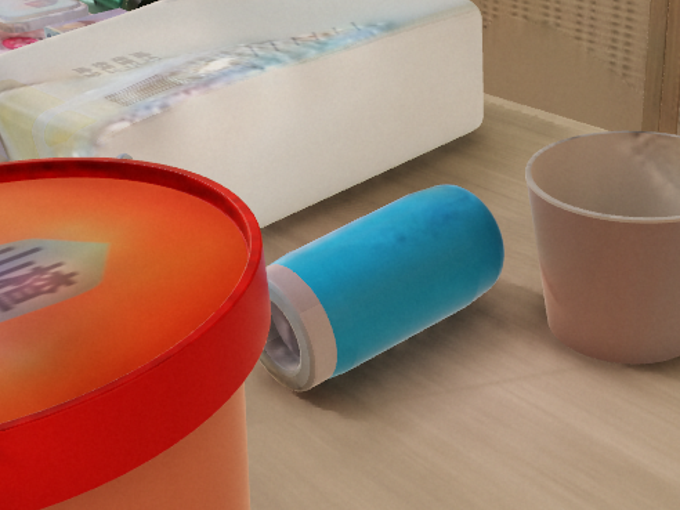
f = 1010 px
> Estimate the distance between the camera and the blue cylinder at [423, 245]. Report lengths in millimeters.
356mm
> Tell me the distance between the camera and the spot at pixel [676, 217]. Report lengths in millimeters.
315mm
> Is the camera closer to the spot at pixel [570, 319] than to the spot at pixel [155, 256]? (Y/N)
N
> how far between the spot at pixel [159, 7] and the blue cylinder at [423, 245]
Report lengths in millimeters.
264mm
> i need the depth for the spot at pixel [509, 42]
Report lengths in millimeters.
1559mm
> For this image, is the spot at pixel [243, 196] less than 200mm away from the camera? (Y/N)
N
